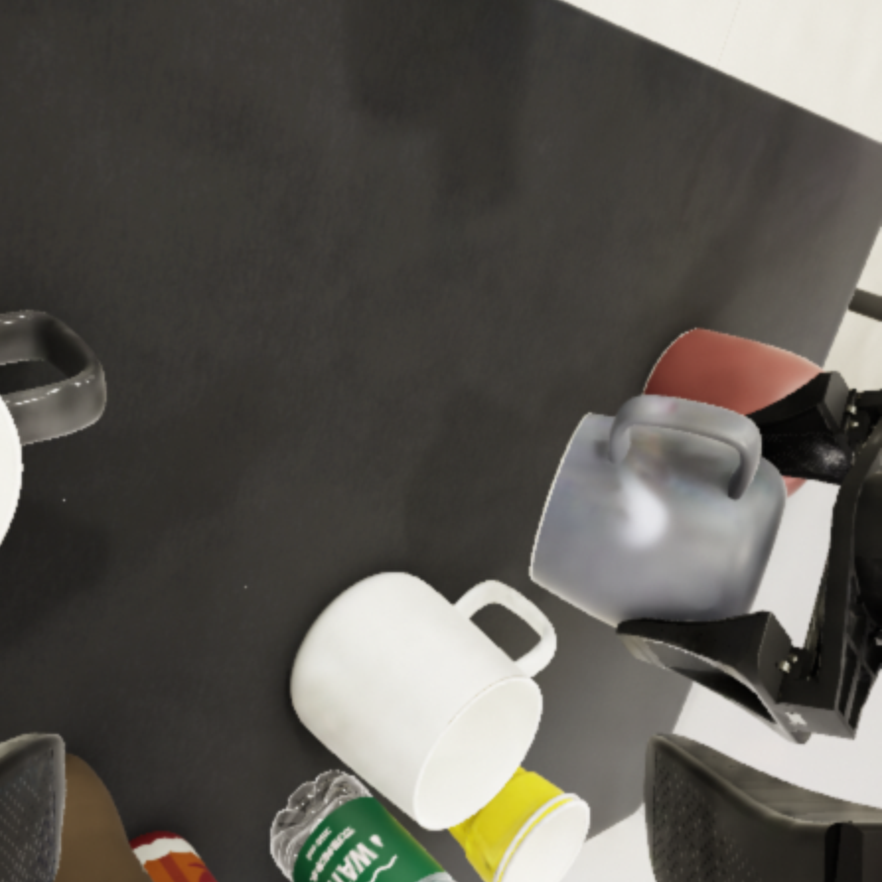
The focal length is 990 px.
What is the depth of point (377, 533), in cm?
49.1
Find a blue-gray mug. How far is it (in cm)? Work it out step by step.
Pixel: (687, 510)
Endpoints: (552, 481), (773, 549)
Size in pixels = sqrt((773 - 552)^2 + (549 - 481)^2) = 231 px
True size ≈ 8.8 cm
Depth = focal length * true size / size in pixels = 990 * 8.8 / 231 = 37.7 cm
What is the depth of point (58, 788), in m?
0.166
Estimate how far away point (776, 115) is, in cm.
58.3
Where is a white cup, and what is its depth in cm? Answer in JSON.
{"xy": [444, 709], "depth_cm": 43.3}
